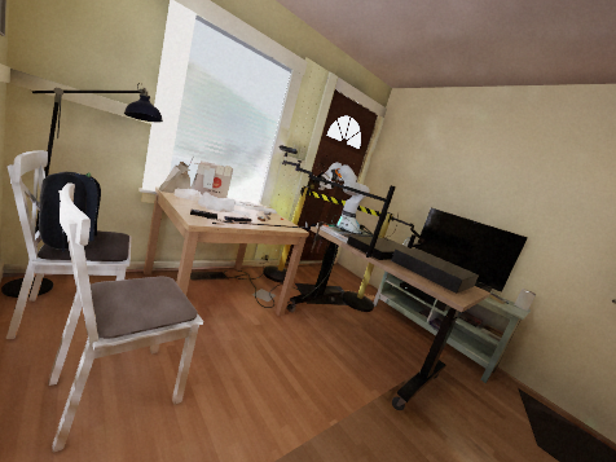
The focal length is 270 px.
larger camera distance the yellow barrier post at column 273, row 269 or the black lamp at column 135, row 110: yellow barrier post
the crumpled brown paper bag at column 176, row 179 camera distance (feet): 7
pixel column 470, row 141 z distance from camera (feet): 9
